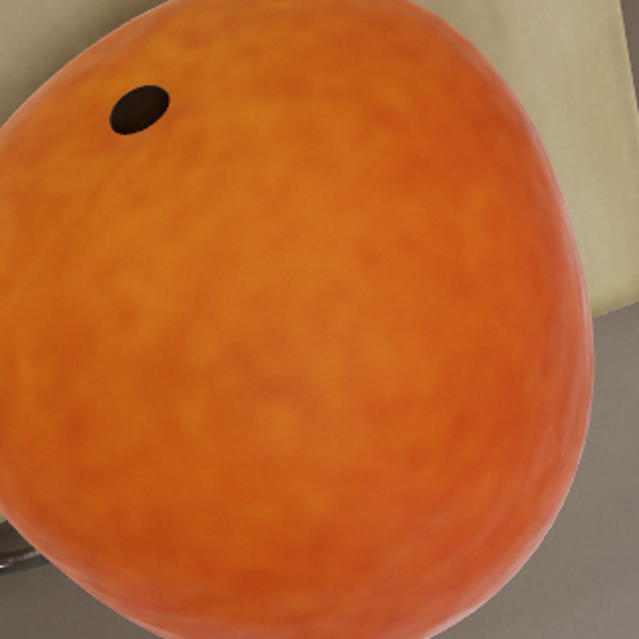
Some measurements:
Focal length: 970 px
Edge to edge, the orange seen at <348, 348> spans 6.1 centimeters.
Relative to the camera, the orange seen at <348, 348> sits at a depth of 7.7 centimeters.
